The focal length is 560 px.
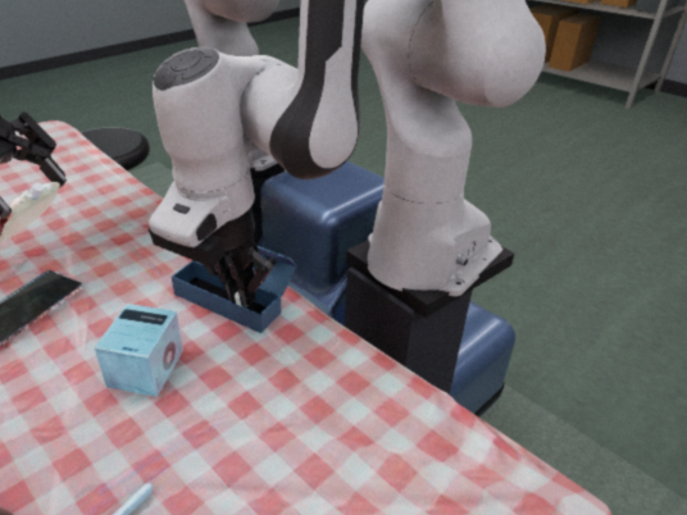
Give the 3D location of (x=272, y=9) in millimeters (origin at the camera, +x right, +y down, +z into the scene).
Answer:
(-121, -420, 944)

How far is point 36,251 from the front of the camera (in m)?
0.90

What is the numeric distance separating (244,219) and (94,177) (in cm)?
60.3

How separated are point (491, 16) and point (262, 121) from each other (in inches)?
10.20

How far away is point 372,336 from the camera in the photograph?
91.2cm

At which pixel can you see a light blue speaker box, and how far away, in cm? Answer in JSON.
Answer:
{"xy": [135, 332], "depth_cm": 65.5}

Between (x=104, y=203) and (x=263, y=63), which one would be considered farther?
(x=104, y=203)

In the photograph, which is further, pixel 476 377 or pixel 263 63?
pixel 476 377

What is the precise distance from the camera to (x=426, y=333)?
2.848ft

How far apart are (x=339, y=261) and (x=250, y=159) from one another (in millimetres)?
280

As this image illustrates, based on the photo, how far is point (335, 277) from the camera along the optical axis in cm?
105.9

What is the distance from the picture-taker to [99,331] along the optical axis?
0.75m

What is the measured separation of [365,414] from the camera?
66.3 centimetres

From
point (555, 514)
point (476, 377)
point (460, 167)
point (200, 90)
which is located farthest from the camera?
point (476, 377)

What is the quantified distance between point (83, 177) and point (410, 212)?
2.344 feet

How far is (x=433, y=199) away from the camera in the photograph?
0.75 m

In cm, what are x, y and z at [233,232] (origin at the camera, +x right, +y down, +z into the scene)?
(-13.1, -3.0, 66.4)

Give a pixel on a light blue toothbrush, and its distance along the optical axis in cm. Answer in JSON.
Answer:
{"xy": [136, 500], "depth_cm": 54.5}

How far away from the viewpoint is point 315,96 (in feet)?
1.77
